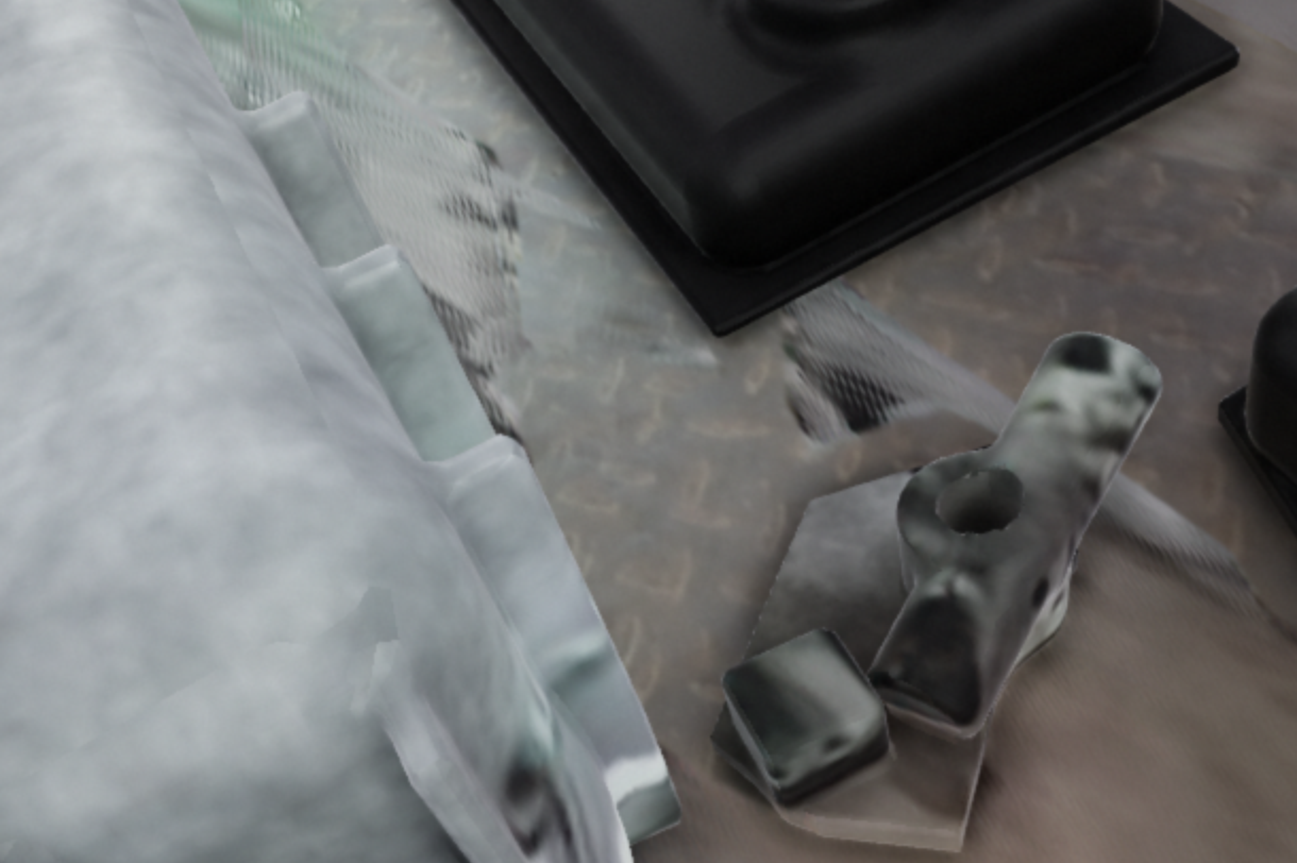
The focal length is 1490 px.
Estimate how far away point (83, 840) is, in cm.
28.6
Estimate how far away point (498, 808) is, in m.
0.328
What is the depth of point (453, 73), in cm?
74.8
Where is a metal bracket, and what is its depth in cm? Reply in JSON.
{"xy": [847, 721], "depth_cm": 42.3}
